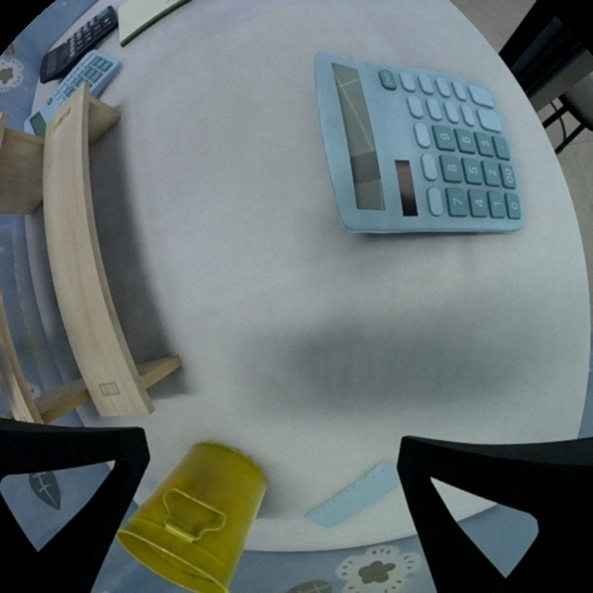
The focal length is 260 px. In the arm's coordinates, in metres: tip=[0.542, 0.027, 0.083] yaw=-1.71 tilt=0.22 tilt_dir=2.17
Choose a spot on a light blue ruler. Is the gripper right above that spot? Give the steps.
Light blue ruler: at (324, 512)
Where the gripper would land: (309, 350)
Error right in the picture ~ 0.021 m
Error up in the picture ~ -0.182 m
Picture right, in the arm's axes = (cos(yaw), sin(yaw)) = (cos(-1.71), sin(-1.71)) = (-0.139, -0.990)
Picture up, in the arm's axes = (-sin(yaw), cos(yaw)) = (0.990, -0.139)
Move = error right * picture right + error up * picture up = 0.021 * (-0.139, -0.990) + (-0.182) * (0.990, -0.139) = (-0.183, 0.005) m
Target = tip + move = (0.542, 0.027) + (-0.183, 0.005) = (0.359, 0.032) m
Distance to move = sqrt((-0.183)**2 + 0.005**2) = 0.183 m
Lined up (within 0.02 m)? 0.183 >= 0.02, so no
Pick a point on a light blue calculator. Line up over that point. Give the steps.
Light blue calculator: at (447, 150)
Where the gripper would land: (309, 350)
Error right in the picture ~ 0.090 m
Error up in the picture ~ 0.137 m
Picture right, in the arm's axes = (cos(yaw), sin(yaw)) = (cos(-1.71), sin(-1.71)) = (-0.139, -0.990)
Picture up, in the arm's axes = (-sin(yaw), cos(yaw)) = (0.990, -0.139)
Move = error right * picture right + error up * picture up = 0.090 * (-0.139, -0.990) + 0.137 * (0.990, -0.139) = (0.123, -0.108) m
Target = tip + move = (0.542, 0.027) + (0.123, -0.108) = (0.665, -0.081) m
Distance to move = sqrt(0.123**2 + (-0.108)**2) = 0.164 m
Lined up before the move (within 0.02 m)? 0.164 >= 0.02, so no
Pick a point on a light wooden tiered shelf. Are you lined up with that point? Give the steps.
Light wooden tiered shelf: at (114, 395)
Where the gripper would land: (309, 350)
Error right in the picture ~ -0.139 m
Error up in the picture ~ -0.033 m
Picture right, in the arm's axes = (cos(yaw), sin(yaw)) = (cos(-1.71), sin(-1.71)) = (-0.139, -0.990)
Picture up, in the arm's axes = (-sin(yaw), cos(yaw)) = (0.990, -0.139)
Move = error right * picture right + error up * picture up = -0.139 * (-0.139, -0.990) + (-0.033) * (0.990, -0.139) = (-0.013, 0.142) m
Target = tip + move = (0.542, 0.027) + (-0.013, 0.142) = (0.529, 0.169) m
Distance to move = sqrt((-0.013)**2 + 0.142**2) = 0.143 m
Lined up (within 0.02 m)? 0.143 >= 0.02, so no
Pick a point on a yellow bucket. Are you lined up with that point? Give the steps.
Yellow bucket: at (189, 537)
Where the gripper would land: (309, 350)
Error right in the picture ~ -0.058 m
Error up in the picture ~ -0.100 m
Picture right, in the arm's axes = (cos(yaw), sin(yaw)) = (cos(-1.71), sin(-1.71)) = (-0.139, -0.990)
Picture up, in the arm's axes = (-sin(yaw), cos(yaw)) = (0.990, -0.139)
Move = error right * picture right + error up * picture up = -0.058 * (-0.139, -0.990) + (-0.100) * (0.990, -0.139) = (-0.091, 0.071) m
Target = tip + move = (0.542, 0.027) + (-0.091, 0.071) = (0.451, 0.098) m
Distance to move = sqrt((-0.091)**2 + 0.071**2) = 0.115 m
Lined up (within 0.02 m)? 0.115 >= 0.02, so no
